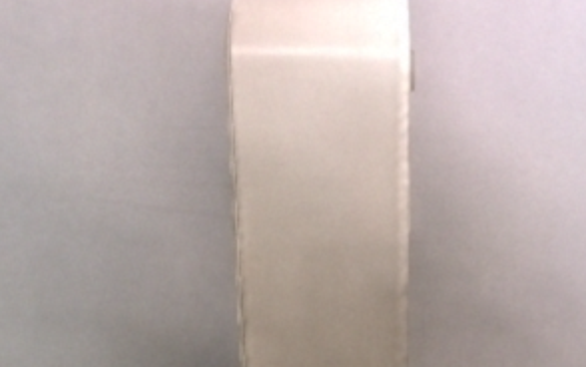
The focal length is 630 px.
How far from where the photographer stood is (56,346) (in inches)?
7.38

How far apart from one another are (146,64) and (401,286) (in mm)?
99

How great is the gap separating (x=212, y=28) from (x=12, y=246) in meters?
0.082

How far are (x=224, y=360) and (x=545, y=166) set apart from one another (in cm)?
10.3

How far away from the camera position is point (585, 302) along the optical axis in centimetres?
16.7

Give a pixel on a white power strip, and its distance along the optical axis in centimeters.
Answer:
(331, 236), 9.6 centimeters

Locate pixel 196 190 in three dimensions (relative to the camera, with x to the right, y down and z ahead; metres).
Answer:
(-0.025, 0.002, 0.172)

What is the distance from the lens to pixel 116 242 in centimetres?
17.8

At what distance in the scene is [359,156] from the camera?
0.092 m

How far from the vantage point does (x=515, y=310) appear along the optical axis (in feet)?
0.558

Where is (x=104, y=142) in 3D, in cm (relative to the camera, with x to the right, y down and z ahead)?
(-4.9, -1.1, 17.1)

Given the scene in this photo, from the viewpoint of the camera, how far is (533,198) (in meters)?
0.162

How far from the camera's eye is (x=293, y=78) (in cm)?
9.1

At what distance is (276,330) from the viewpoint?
0.101 metres

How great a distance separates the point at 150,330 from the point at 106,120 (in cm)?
6.0
